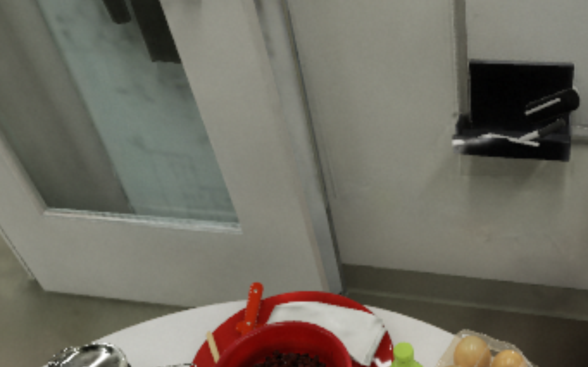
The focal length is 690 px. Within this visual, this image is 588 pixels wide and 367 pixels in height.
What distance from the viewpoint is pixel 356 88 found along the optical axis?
1531 mm

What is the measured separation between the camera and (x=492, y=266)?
5.615 feet

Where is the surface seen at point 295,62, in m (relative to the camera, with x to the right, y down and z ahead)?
(0.011, -0.248, 1.510)

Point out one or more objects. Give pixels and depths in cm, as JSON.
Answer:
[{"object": "red bowl", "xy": [257, 343], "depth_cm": 84.6}]

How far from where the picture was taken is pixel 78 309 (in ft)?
7.00

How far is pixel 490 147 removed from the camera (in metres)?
1.37

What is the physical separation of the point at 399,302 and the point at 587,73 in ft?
2.78

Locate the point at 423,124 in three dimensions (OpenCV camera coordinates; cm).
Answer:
(28.6, -12.8, 152.3)

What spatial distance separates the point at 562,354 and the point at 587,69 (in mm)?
736

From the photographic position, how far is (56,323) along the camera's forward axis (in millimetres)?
2108

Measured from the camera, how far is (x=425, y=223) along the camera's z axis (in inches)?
67.04

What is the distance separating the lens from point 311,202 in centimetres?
174.1

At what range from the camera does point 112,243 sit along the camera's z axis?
1.95m

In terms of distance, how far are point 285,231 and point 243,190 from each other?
14.3 cm

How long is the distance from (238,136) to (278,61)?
18.1 centimetres
